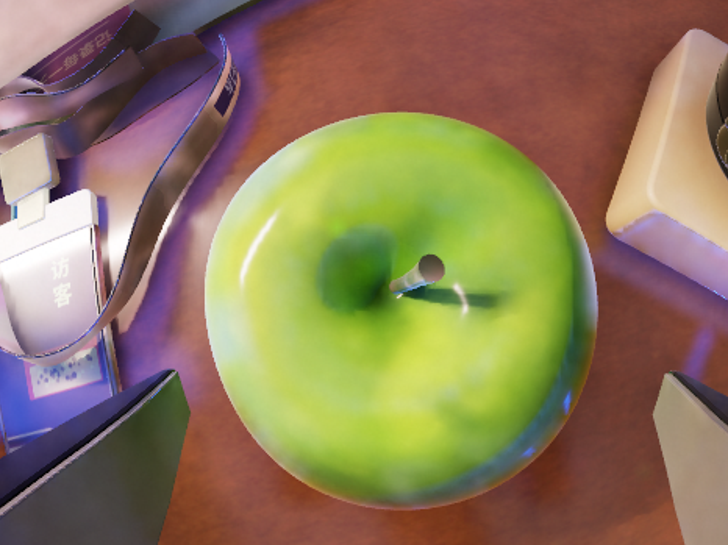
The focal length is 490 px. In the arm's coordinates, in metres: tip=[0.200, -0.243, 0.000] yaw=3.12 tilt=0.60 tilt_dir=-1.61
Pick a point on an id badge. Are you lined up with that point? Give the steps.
Id badge: pixel (44, 311)
Spot straight below the gripper: (424, 389)
Offset right in the image ~ -0.134 m
Offset up in the image ~ 0.021 m
Image right, in the arm's axes = (cos(yaw), sin(yaw)) = (cos(3.12), sin(3.12)) = (-1.000, 0.022)
Image up, in the arm's axes = (-sin(yaw), cos(yaw)) = (-0.022, -1.000)
Move = offset right * image right + offset up * image up = -0.134 * (-1.000, 0.022) + 0.021 * (-0.022, -1.000) = (0.134, -0.024) m
Target = tip + move = (0.200, -0.243) + (0.134, -0.024) = (0.334, -0.267) m
Distance to move = sqrt(0.134**2 + (-0.024)**2) = 0.136 m
Lined up (within 0.02 m)? 0.136 >= 0.02, so no
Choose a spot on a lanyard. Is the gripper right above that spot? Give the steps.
Lanyard: pixel (119, 77)
Spot straight below the gripper: (424, 389)
Offset right in the image ~ -0.113 m
Offset up in the image ~ 0.108 m
Image right, in the arm's axes = (cos(yaw), sin(yaw)) = (cos(3.12), sin(3.12)) = (-1.000, 0.022)
Image up, in the arm's axes = (-sin(yaw), cos(yaw)) = (-0.022, -1.000)
Move = offset right * image right + offset up * image up = -0.113 * (-1.000, 0.022) + 0.108 * (-0.022, -1.000) = (0.111, -0.110) m
Target = tip + move = (0.200, -0.243) + (0.111, -0.110) = (0.311, -0.353) m
Distance to move = sqrt(0.111**2 + (-0.110)**2) = 0.156 m
Lined up (within 0.02 m)? 0.156 >= 0.02, so no
